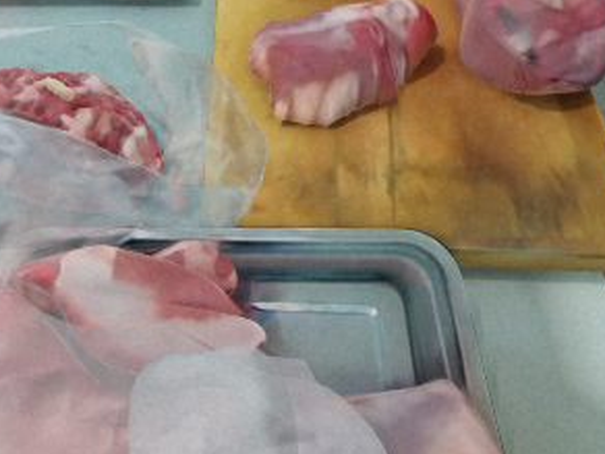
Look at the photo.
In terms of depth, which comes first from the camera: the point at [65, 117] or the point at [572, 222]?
point at [65, 117]

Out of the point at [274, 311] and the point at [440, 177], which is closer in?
point at [274, 311]

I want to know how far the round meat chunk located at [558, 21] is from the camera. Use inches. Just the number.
15

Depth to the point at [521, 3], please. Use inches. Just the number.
14

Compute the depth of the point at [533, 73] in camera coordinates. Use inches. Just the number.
15

